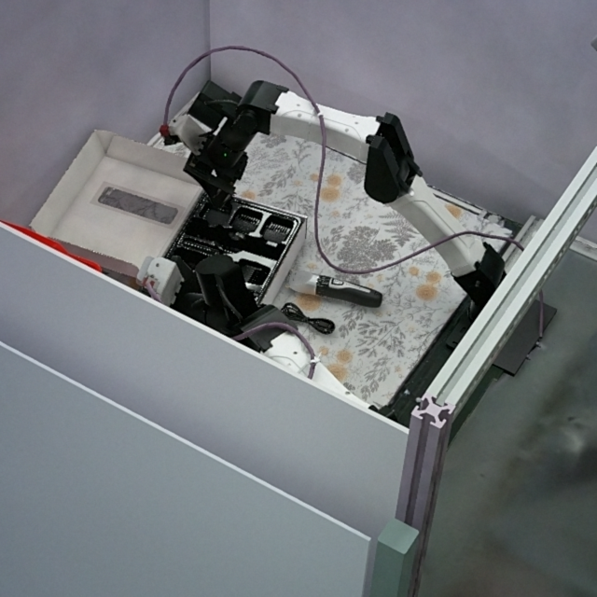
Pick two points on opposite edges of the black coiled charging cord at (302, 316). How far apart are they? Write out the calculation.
Real size ≈ 10.6 cm
Opposite edges: (282, 307), (333, 330)
Size in pixels = sqrt((333 - 282)^2 + (330 - 307)^2) = 56 px
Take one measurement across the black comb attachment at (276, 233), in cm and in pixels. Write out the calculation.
Real size ≈ 4.8 cm
Opposite edges: (264, 230), (288, 237)
Size in pixels = sqrt((288 - 264)^2 + (237 - 230)^2) = 25 px
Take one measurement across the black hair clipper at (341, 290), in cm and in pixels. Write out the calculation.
Real size ≈ 17.9 cm
Opposite edges: (288, 278), (382, 299)
Size in pixels = sqrt((382 - 288)^2 + (299 - 278)^2) = 96 px
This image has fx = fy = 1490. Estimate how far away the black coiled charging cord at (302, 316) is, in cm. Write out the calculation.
Distance = focal length * real size / size in pixels = 1490 * 10.6 / 56 = 282.0 cm
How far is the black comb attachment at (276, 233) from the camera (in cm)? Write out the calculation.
Distance = focal length * real size / size in pixels = 1490 * 4.8 / 25 = 286.1 cm
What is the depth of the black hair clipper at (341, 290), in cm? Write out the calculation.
Distance = focal length * real size / size in pixels = 1490 * 17.9 / 96 = 277.8 cm
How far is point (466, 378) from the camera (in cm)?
136.5
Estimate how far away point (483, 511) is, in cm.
247.1
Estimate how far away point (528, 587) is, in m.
2.38
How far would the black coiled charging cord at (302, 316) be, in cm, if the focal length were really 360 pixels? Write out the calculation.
Distance = focal length * real size / size in pixels = 360 * 10.6 / 56 = 68.1 cm
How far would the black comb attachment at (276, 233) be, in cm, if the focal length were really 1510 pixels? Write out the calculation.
Distance = focal length * real size / size in pixels = 1510 * 4.8 / 25 = 289.9 cm
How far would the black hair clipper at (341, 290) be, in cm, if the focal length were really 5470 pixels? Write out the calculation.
Distance = focal length * real size / size in pixels = 5470 * 17.9 / 96 = 1019.9 cm
